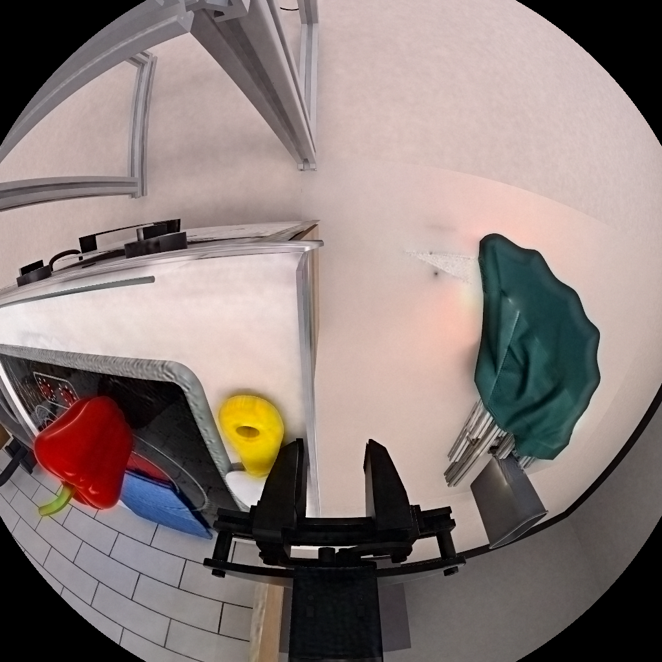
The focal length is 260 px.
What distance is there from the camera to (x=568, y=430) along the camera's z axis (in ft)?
2.950

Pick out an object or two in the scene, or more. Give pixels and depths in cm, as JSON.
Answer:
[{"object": "red capsicum", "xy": [73, 453], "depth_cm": 6.2}, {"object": "blue cloth", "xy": [151, 496], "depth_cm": 14.8}, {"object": "dark green sheet", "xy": [532, 381], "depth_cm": 60.8}]

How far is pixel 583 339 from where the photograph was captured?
0.561 m

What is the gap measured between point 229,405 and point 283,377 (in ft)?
0.081

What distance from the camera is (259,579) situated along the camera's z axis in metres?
0.064

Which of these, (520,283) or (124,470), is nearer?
(124,470)

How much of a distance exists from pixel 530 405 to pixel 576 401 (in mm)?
311

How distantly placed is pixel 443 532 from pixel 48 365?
240 millimetres

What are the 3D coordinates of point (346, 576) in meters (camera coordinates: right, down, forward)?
(0.005, 0.081, 0.059)

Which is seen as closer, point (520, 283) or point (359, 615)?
point (359, 615)

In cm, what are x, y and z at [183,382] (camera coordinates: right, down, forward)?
(-6.3, 2.2, 9.8)

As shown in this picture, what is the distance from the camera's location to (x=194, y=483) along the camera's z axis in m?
0.136

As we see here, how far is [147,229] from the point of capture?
118 mm

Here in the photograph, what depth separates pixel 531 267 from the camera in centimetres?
48.9

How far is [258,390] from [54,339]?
0.139 m

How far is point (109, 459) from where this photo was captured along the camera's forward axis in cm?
8.1

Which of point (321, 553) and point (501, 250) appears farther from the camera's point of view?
point (501, 250)

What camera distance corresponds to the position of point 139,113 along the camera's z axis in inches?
14.51
